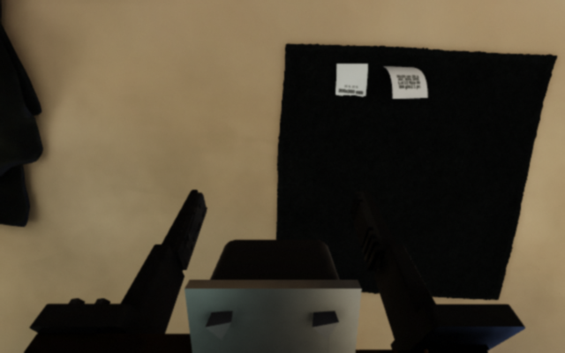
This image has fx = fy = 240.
* **camera depth of point (220, 30):** 27.0 cm.
* **point (547, 308) range from camera:** 32.2 cm.
* **estimated 3D distance, point (82, 344) to point (18, 254):** 40.1 cm.
* **larger camera distance point (537, 63) or point (18, 254):** Point (18, 254).
* **farther target (point (268, 134), point (82, 344)):** Point (268, 134).
